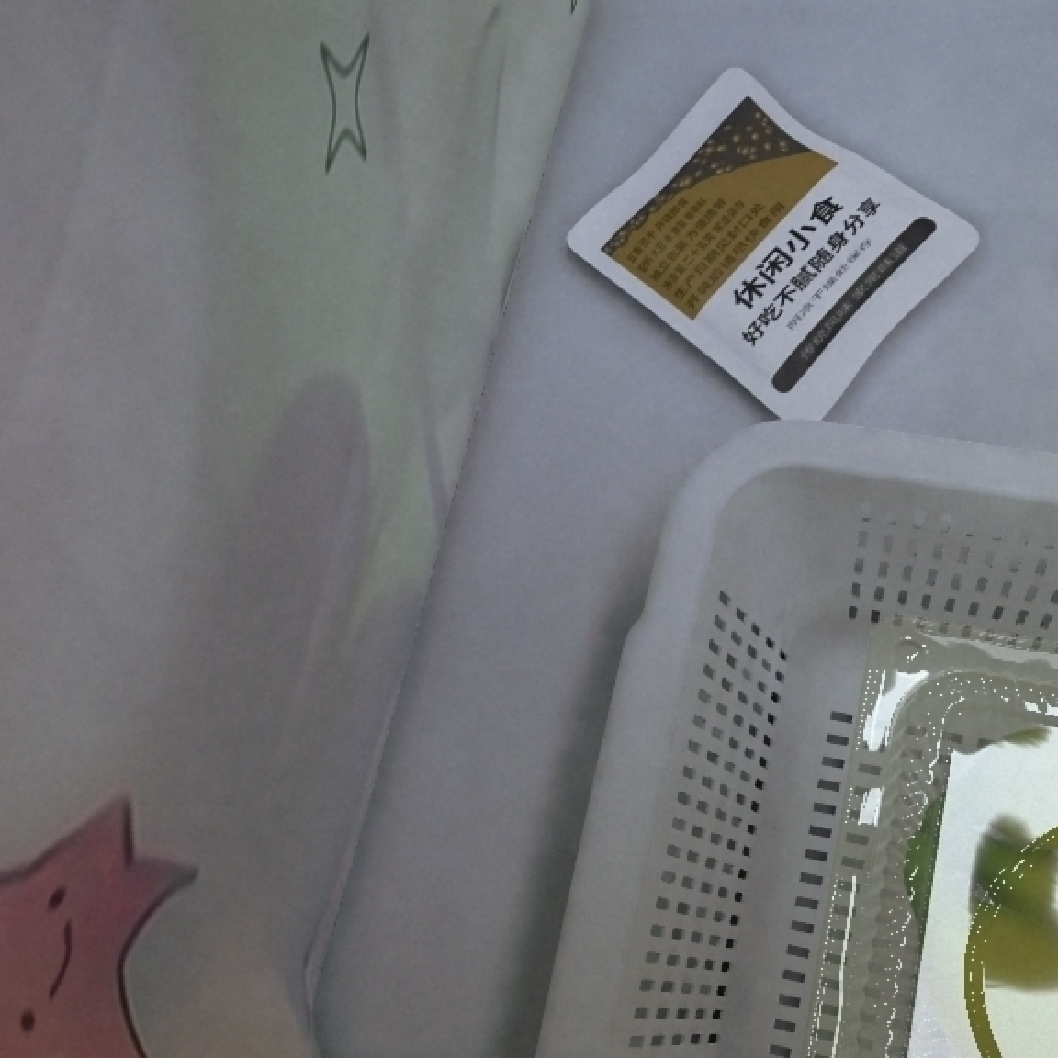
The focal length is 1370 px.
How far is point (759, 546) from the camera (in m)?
0.405
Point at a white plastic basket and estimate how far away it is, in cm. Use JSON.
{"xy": [741, 518], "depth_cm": 38.9}
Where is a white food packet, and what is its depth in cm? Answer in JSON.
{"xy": [704, 254], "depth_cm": 50.4}
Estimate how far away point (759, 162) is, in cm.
51.1
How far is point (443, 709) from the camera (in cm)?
48.1
